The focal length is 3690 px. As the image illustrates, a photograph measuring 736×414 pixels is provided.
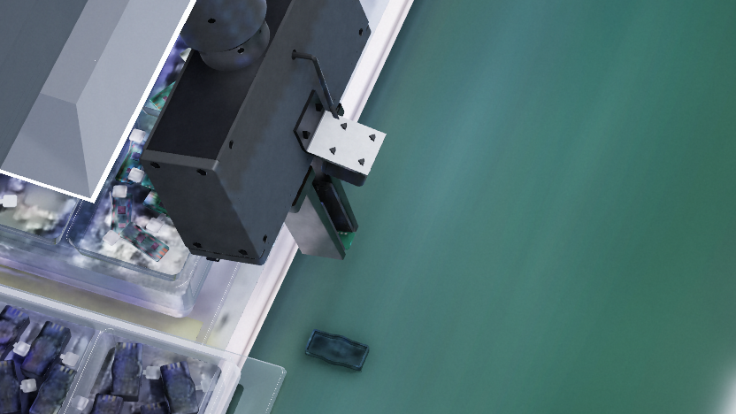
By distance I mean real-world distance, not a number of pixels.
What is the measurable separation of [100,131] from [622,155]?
1.251 metres

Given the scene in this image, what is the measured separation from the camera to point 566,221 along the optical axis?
2.072 m

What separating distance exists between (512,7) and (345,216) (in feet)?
0.753

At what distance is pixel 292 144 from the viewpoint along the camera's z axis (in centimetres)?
189.2

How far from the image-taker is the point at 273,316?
80.41 inches

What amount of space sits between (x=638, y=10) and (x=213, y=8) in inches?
16.13

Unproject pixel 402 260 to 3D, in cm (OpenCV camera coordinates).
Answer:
(1.9, 3.0, 206.0)

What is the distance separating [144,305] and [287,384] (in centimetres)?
9.2

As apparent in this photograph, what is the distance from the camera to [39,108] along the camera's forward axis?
0.844 meters

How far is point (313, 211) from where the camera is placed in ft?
6.393

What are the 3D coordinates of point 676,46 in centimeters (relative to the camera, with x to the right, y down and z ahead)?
(17.8, -9.3, 213.4)

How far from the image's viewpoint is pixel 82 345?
2.011m

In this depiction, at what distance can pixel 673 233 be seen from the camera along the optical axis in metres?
2.066

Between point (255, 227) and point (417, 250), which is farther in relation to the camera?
point (417, 250)

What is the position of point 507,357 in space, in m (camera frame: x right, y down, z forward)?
(0.076, 0.083, 2.025)

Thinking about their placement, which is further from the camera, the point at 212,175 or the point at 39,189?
the point at 39,189

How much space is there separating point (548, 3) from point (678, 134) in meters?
0.117

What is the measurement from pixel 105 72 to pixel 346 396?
1172mm

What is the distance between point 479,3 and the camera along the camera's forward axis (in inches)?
84.76

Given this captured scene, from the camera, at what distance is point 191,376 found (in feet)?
6.559

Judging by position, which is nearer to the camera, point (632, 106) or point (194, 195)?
point (194, 195)
